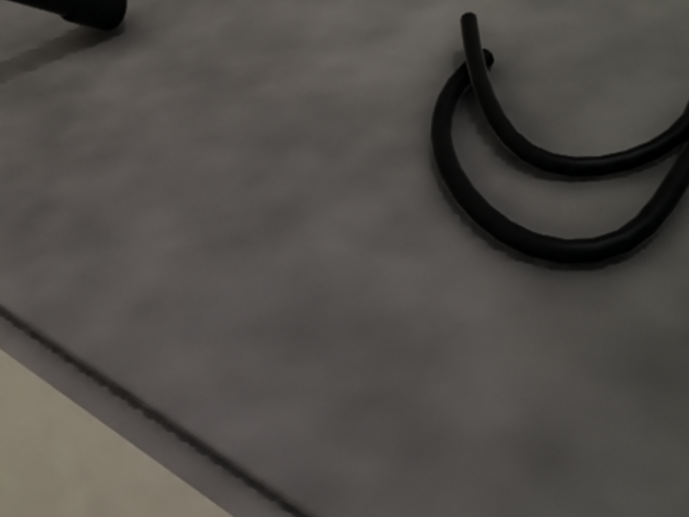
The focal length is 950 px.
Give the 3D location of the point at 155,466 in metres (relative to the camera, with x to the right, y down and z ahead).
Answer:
(-0.047, 0.051, 0.228)

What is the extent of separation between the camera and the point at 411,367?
0.784ft

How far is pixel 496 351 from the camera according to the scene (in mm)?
240

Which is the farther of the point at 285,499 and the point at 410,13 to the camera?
the point at 410,13

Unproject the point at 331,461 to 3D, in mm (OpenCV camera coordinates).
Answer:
(-3, 48, 220)

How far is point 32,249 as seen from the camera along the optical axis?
29.6cm

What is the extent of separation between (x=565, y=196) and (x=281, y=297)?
0.285 feet

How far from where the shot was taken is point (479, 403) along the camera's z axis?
0.228 m

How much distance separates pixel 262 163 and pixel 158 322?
0.075 m

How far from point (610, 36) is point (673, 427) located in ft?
0.559

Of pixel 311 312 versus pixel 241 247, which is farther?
pixel 241 247

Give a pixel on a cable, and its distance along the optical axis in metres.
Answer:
(683, 166), 0.273 metres

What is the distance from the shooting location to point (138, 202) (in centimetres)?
30.7

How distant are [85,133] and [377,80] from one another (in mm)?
106

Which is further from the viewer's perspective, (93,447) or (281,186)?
(281,186)

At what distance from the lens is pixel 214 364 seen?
0.815 ft

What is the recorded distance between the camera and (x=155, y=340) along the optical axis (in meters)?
0.258

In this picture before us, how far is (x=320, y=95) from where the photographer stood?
340mm
